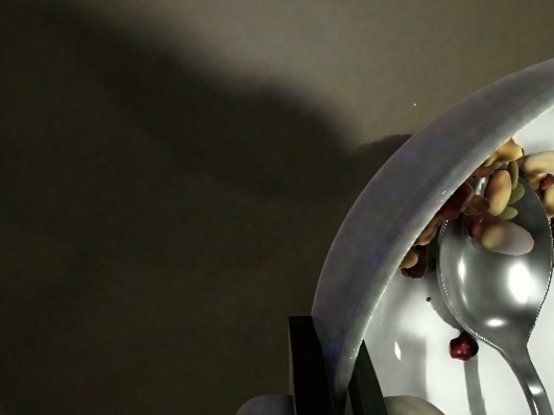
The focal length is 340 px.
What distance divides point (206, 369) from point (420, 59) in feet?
0.708

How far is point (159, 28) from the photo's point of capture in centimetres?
16.7

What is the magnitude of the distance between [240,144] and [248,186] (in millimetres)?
23

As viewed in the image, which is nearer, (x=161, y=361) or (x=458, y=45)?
(x=458, y=45)

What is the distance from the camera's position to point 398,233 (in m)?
0.064

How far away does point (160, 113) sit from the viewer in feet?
0.577

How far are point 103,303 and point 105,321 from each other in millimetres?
11

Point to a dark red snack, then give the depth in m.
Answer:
[465, 350], 0.138 m

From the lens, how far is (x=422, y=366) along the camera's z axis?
14.0cm

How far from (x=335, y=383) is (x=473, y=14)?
195 millimetres

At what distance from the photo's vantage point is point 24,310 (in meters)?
0.194

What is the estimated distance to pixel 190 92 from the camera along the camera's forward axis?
0.573 ft

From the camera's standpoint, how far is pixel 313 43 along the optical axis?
0.174m

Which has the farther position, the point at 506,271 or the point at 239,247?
the point at 239,247

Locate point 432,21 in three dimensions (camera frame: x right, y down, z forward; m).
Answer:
(0.080, -0.096, 0.176)

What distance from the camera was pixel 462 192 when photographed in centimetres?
10.2

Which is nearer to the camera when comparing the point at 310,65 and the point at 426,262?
the point at 426,262

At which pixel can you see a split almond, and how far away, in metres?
(497, 239), 0.115 metres

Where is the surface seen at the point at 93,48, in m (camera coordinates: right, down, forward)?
(-0.088, -0.076, 0.167)
